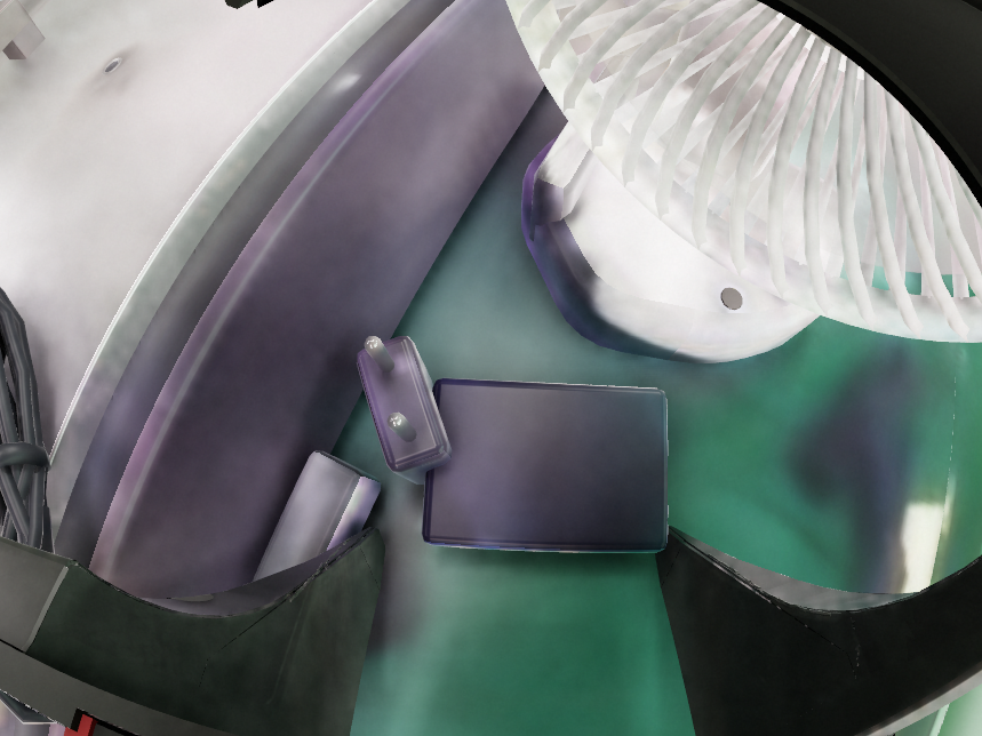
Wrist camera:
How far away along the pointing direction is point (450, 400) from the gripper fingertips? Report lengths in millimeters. Approx. 19 mm
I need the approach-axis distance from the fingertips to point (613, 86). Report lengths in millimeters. Approx. 17 mm
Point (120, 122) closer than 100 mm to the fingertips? No
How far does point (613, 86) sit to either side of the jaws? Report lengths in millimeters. 18 mm to the right
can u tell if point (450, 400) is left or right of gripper Left
